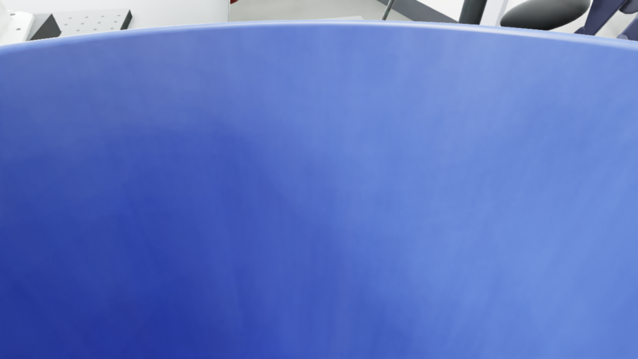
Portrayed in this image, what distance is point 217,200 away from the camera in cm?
6.3

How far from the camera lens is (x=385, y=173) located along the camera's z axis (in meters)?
0.065

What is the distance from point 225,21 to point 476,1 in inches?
15.91

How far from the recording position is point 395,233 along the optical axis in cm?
6.8

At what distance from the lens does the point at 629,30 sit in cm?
105.8

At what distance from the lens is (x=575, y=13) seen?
1304 millimetres

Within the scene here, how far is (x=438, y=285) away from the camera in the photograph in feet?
0.215

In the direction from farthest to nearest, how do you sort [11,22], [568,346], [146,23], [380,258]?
[146,23] → [11,22] → [380,258] → [568,346]

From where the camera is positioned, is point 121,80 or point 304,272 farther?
point 304,272

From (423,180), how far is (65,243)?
0.172 feet

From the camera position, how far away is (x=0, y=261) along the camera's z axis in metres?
0.038

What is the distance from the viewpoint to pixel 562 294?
48 millimetres

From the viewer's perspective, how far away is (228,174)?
0.205 ft

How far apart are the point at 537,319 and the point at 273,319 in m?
0.048

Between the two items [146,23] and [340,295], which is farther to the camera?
[146,23]

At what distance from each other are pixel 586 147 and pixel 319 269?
0.049m

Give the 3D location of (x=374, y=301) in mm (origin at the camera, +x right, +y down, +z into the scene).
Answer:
(11, 25, 74)

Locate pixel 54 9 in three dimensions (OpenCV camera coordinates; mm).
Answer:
(-479, -308, 668)

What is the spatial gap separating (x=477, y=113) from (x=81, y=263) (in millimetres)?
58

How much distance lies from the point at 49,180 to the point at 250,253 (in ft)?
0.114

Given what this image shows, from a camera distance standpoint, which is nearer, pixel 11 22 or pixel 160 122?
pixel 160 122

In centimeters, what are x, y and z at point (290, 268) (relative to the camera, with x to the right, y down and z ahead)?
(-0.6, 1.8, 7.3)

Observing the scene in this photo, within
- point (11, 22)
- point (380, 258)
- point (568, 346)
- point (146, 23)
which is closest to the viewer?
point (568, 346)
